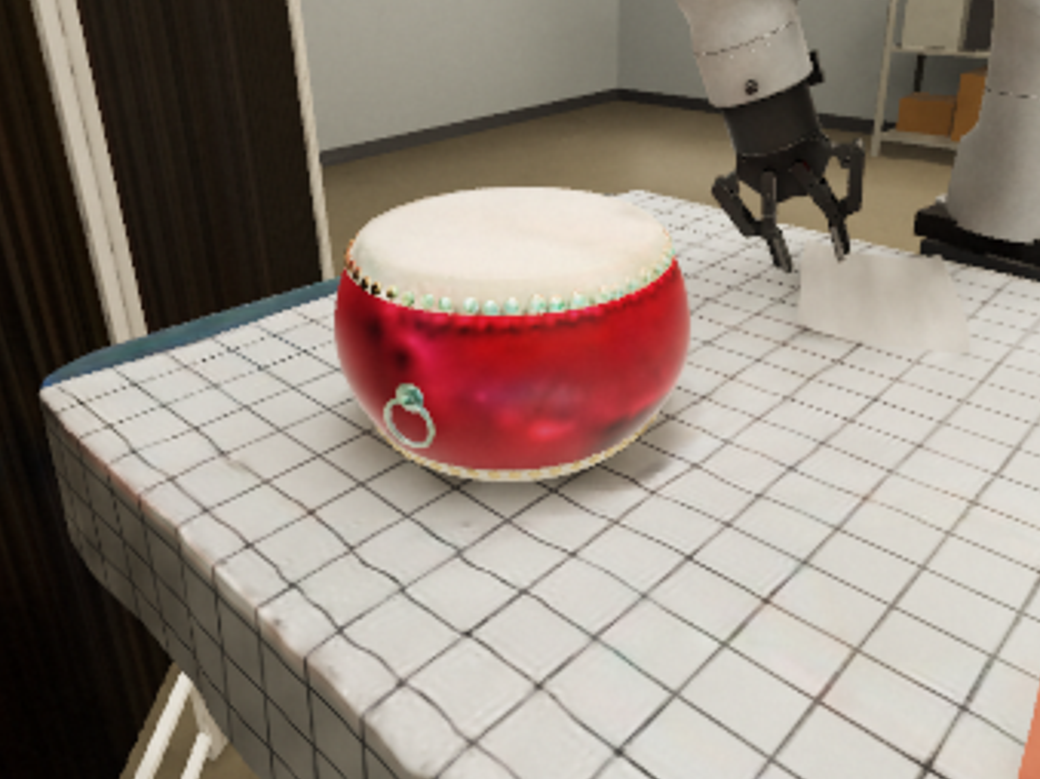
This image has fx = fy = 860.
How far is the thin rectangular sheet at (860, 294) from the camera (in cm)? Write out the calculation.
True span: about 13.9 cm
Opposite edges: (800, 287), (962, 306)
Span in the image = sqrt((962 - 800)^2 + (306 - 287)^2) = 163 px
Distance from the camera = focal length * true span / span in the image = 860 * 13.9 / 163 = 73.3 cm
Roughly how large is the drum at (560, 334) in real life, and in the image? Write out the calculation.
True span: about 21.6 cm
Opposite edges: (334, 334), (689, 334)
Span in the image = 689 - 334 = 355 px
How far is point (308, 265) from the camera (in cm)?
141.8
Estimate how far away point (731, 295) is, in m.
0.791
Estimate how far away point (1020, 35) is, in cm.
81.5
